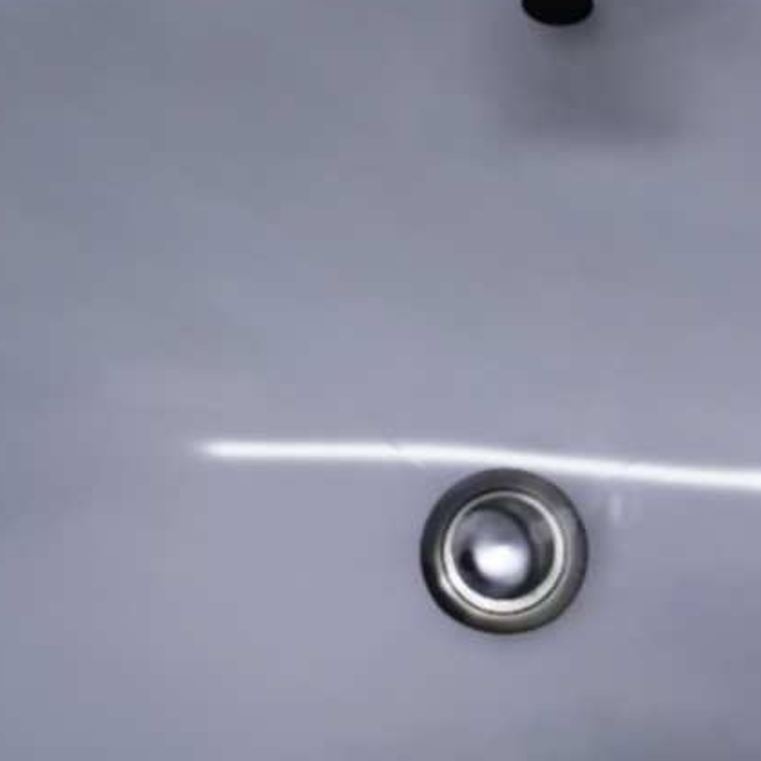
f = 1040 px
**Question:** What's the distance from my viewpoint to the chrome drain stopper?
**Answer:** ~376 millimetres

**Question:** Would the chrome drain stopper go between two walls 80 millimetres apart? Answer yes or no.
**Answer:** Yes

